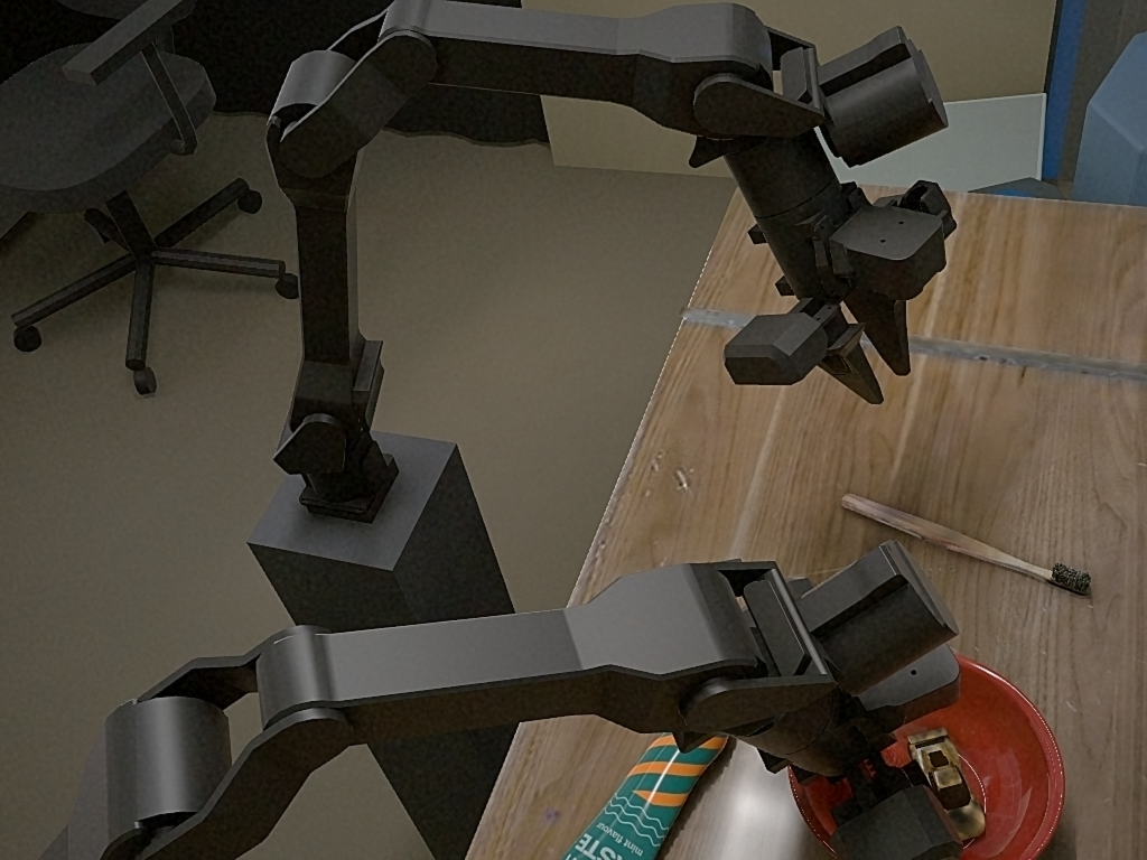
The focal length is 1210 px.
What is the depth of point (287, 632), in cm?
53.3
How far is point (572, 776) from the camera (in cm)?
83.7
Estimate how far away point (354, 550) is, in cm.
100.6
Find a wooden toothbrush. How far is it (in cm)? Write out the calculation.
Location: (928, 533)
Endpoints: (842, 497), (1089, 585)
Span in pixels = √((1089 − 842)² + (585 − 497)²) = 262 px
True span ≈ 18.8 cm
Depth = focal length × true span ÷ span in pixels = 1210 × 18.8 ÷ 262 = 86.8 cm
